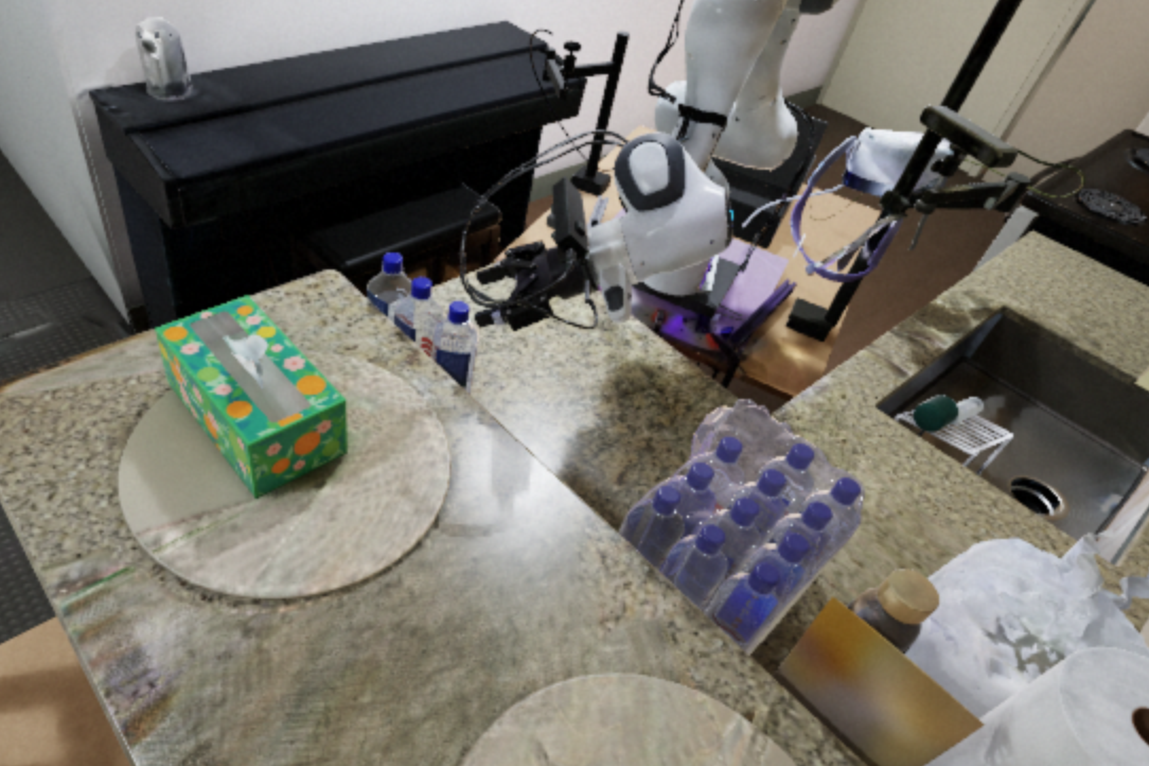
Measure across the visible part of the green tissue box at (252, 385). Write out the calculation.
Actual size ≈ 24.4 cm
Endpoints: (197, 312), (315, 468)
Apparent size = √((315 - 197)² + (468 - 312)²) = 196 px
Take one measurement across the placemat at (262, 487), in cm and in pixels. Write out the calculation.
Actual size ≈ 37.3 cm
Endpoints: (129, 528), (445, 432)
Apparent size = √((445 - 129)² + (528 - 432)²) = 330 px
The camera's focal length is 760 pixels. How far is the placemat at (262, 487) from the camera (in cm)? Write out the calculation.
Depth = focal length × actual size / apparent size = 760 × 37.3 / 330 = 85.9 cm
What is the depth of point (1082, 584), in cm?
79.3
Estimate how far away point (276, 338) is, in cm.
90.8
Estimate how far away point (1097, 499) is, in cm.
140.2
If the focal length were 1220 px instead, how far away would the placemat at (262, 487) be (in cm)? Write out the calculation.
Depth = focal length × actual size / apparent size = 1220 × 37.3 / 330 = 137.9 cm
